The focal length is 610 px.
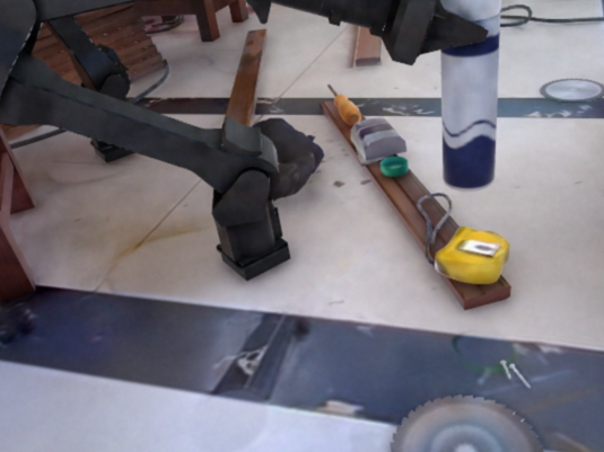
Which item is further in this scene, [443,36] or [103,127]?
[103,127]

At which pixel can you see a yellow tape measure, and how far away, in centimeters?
(476,254), 62.2 centimeters

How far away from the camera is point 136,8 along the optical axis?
165.3 centimetres

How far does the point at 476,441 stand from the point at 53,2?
1.703ft

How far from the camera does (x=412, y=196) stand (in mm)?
785

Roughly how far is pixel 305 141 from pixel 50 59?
2.198 ft

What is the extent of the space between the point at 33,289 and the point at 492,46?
0.59 metres

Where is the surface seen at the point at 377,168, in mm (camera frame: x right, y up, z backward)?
(108, 82, -869)

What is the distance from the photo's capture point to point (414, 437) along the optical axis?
49.2cm

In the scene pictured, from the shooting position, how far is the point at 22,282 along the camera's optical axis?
2.448ft

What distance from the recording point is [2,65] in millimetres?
562

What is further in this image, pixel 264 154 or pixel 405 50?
pixel 264 154

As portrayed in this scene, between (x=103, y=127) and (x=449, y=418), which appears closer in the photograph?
(x=449, y=418)

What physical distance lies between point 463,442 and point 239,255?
1.082 feet

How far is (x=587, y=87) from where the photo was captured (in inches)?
40.81

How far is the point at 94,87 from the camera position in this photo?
3.247 feet

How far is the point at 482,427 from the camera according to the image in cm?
49.0

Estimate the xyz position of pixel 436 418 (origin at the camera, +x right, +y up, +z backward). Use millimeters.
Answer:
(112, -161, -505)
